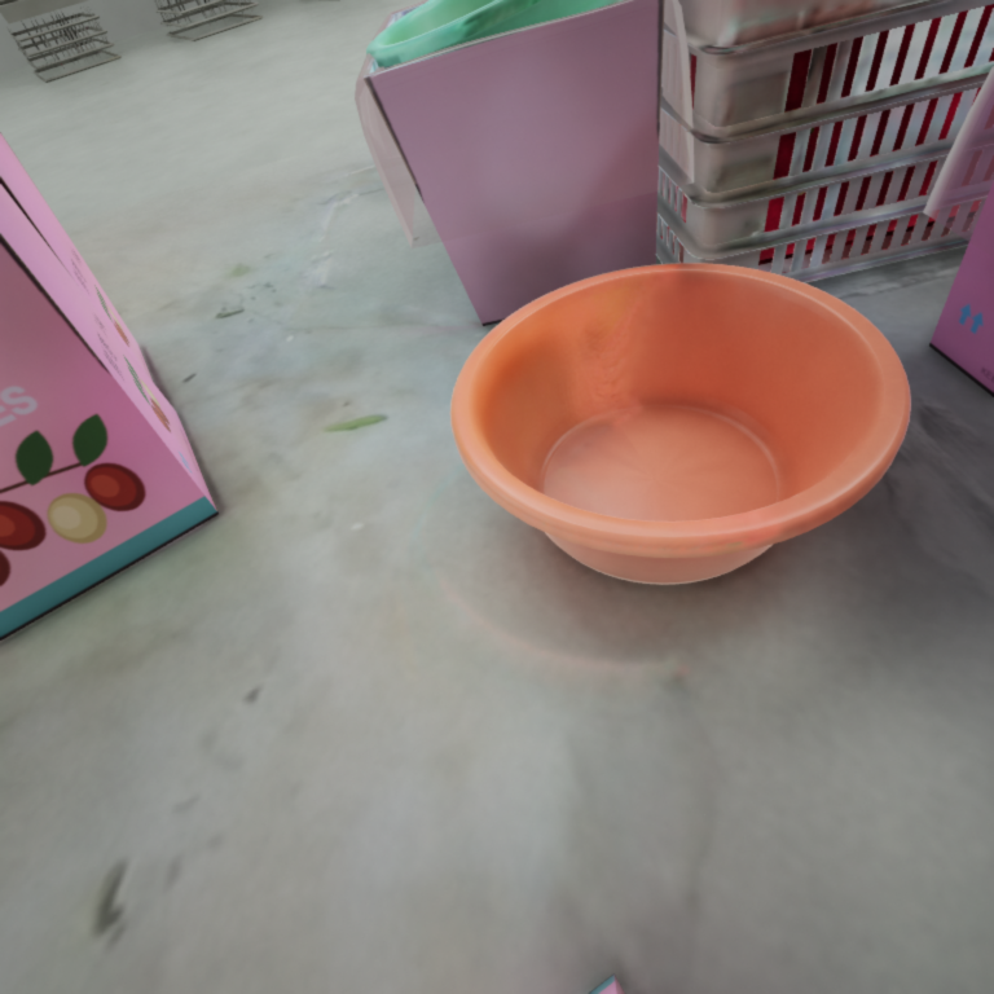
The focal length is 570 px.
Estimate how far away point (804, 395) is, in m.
0.422
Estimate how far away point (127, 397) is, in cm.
44.0
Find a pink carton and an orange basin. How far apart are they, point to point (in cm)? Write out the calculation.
Pink carton: pixel (537, 123), depth ≈ 50.5 cm
Orange basin: pixel (634, 429), depth ≈ 50.3 cm
Gap across the image ≈ 28.2 cm
Depth gap = 50.5 - 50.3 = 0.2 cm
Straight-line distance = √(gap across the image² + depth gap²) = √(28.2² + 0.2²) = 28.2 cm
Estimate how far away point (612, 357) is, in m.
0.502
